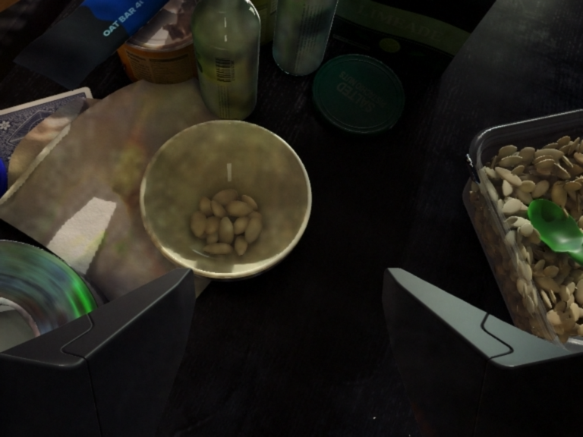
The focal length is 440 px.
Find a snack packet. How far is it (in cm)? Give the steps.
Location: (76, 38)
Edge pixels: (73, 11), (112, 54)
Size in the image = √((112 − 73)² + (54 − 11)²) = 58 px
Real size ≈ 4.5 cm
Depth = focal length × real size ÷ size in the image = 440 × 4.5 ÷ 58 = 34.1 cm
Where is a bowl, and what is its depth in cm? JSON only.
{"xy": [266, 177], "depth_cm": 34.2}
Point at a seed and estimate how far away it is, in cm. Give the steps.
Location: (227, 231)
Edge pixels: (225, 216), (225, 243)
Size in the image = 243 − 216 = 27 px
Real size ≈ 2.1 cm
Depth = focal length × real size ÷ size in the image = 440 × 2.1 ÷ 27 = 34.2 cm
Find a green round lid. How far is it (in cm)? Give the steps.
Location: (364, 92)
Edge pixels: (315, 74), (399, 116)
Size in the image = √((399 − 315)² + (116 − 74)²) = 94 px
Real size ≈ 8.6 cm
Depth = focal length × real size ÷ size in the image = 440 × 8.6 ÷ 94 = 40.3 cm
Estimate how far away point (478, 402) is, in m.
0.07
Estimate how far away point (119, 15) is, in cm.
32.4
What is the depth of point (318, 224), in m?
0.36
